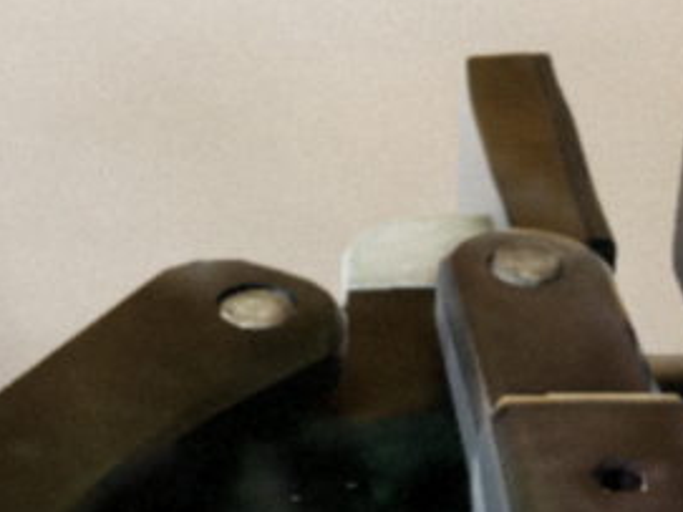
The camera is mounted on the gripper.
(1) Please tell me the depth of the point at (205, 54) as seen from the camera.
(a) 0.117 meters (b) 0.247 meters (c) 0.055 meters (d) 0.026 meters
Solution: (b) 0.247 meters
(2) How long would a straight line from the point at (6, 16) to the point at (533, 404) be?
(a) 0.357 meters (b) 0.773 meters (c) 0.165 meters (d) 1.676 meters
Solution: (c) 0.165 meters
(3) depth of the point at (6, 16)
(a) 0.466 meters (b) 0.251 meters (c) 1.605 meters (d) 0.865 meters
Solution: (b) 0.251 meters
(4) In this image, which is closer: the point at (212, 112) or the point at (533, 404)?
(a) the point at (533, 404) (b) the point at (212, 112)
Solution: (a) the point at (533, 404)
(5) Camera-to-point at (381, 412) range?
(a) 0.120 meters (b) 0.557 meters (c) 0.258 meters (d) 0.055 meters
Solution: (a) 0.120 meters
(6) Determine whether the point at (182, 34) is positioned at a distance of less than 0.2 meters from the camera.
(a) No (b) Yes
Solution: (a) No
